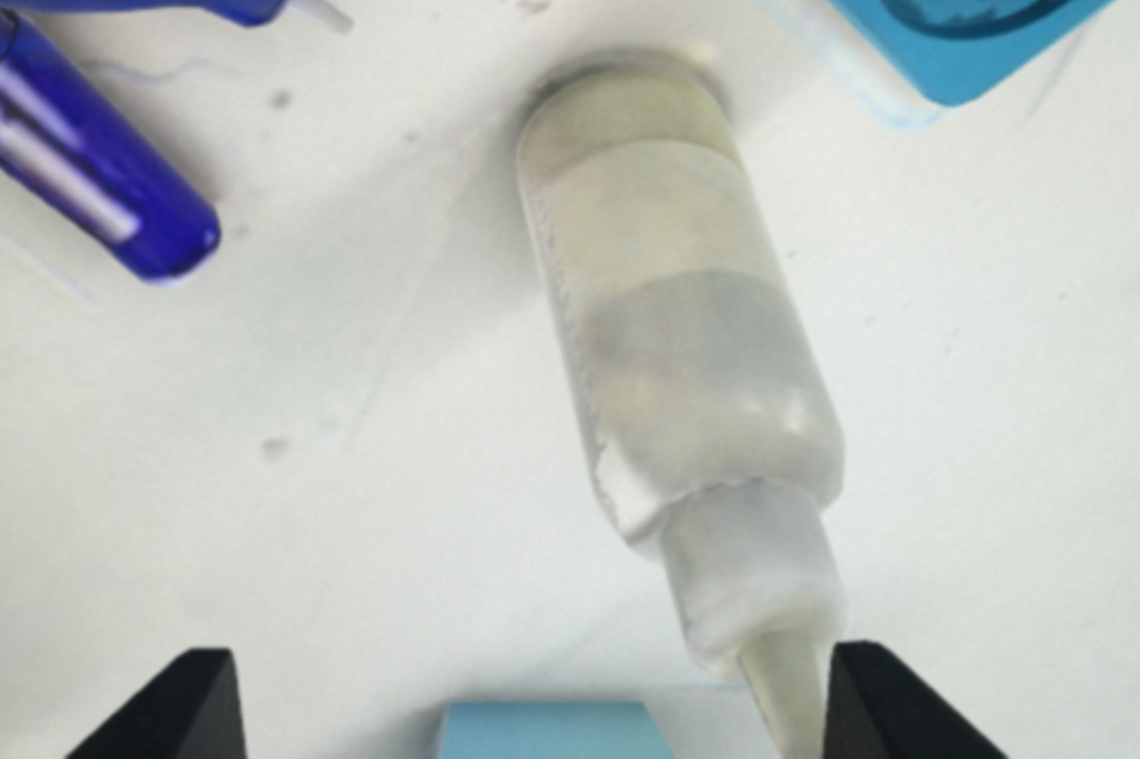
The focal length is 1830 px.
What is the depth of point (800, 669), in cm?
21.7
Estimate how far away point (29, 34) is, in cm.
24.1
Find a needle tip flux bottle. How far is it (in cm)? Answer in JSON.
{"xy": [696, 274], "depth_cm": 24.3}
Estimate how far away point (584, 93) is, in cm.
26.9
